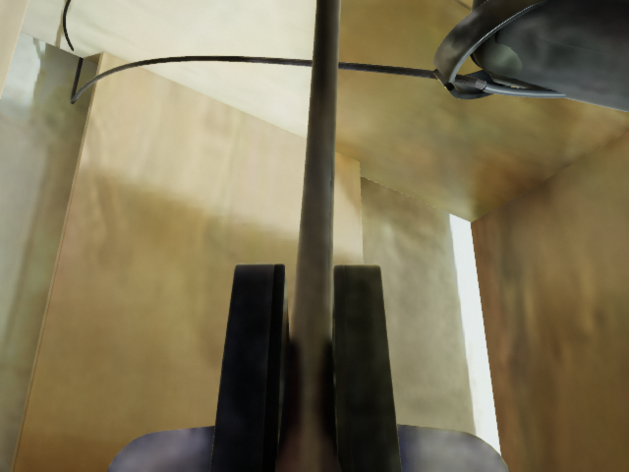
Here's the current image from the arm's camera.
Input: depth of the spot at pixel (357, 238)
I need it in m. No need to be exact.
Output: 0.72 metres
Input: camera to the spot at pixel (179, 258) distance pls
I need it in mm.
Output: 586 millimetres
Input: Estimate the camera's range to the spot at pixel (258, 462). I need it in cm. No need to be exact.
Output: 7 centimetres
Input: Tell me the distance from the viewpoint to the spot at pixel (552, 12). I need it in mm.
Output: 276 millimetres
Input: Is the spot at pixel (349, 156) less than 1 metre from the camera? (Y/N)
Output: Y
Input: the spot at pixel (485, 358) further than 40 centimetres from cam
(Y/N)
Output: Y
